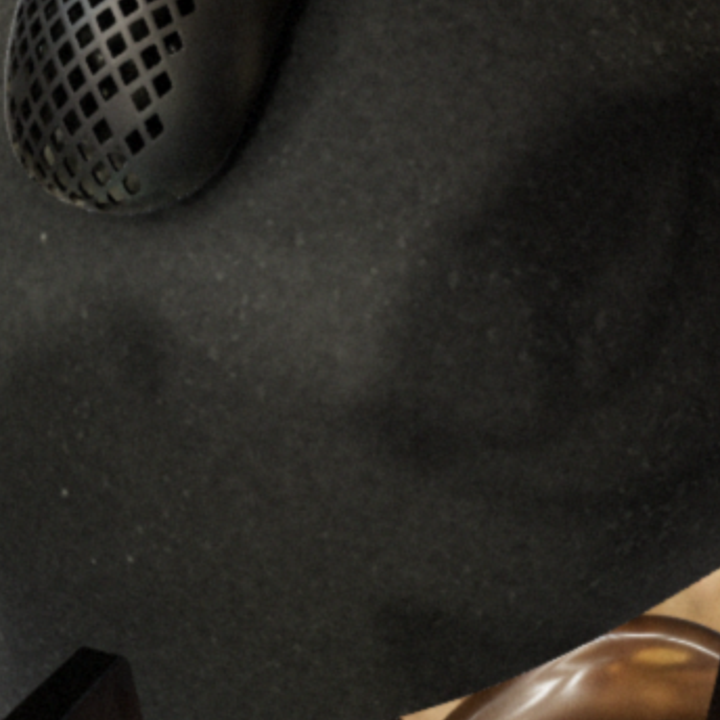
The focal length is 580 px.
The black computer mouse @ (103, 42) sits 9.1 cm from the camera.
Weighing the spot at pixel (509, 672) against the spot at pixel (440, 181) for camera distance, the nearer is the spot at pixel (440, 181).
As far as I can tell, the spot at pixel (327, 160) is 12.2 cm from the camera.
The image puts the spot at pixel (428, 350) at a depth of 12.6 cm.
